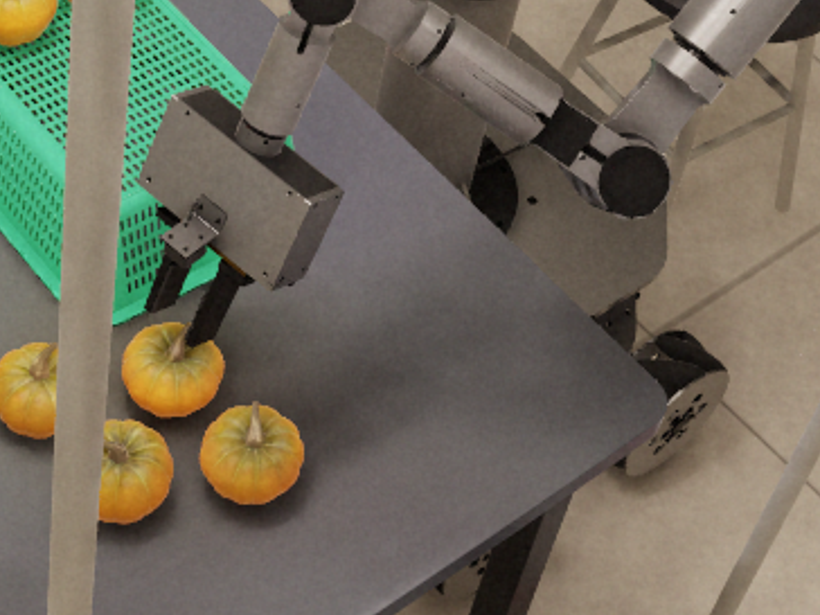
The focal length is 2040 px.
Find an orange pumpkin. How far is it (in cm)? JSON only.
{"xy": [197, 375], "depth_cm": 159.9}
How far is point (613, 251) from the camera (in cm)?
239.7
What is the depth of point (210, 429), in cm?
157.4
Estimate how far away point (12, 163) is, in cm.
170.6
